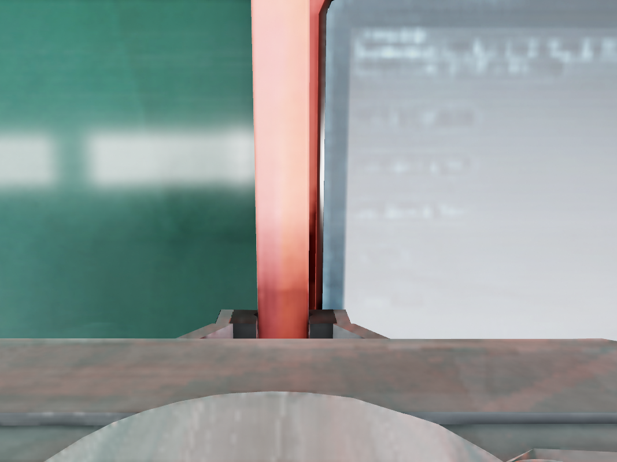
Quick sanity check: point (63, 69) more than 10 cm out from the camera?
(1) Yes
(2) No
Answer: (1) Yes
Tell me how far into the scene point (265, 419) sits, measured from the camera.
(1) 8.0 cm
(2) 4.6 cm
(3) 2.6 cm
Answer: (2) 4.6 cm
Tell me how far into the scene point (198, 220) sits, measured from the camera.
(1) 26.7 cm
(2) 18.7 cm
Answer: (1) 26.7 cm
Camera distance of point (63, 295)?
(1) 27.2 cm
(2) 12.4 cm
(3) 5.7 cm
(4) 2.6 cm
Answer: (1) 27.2 cm
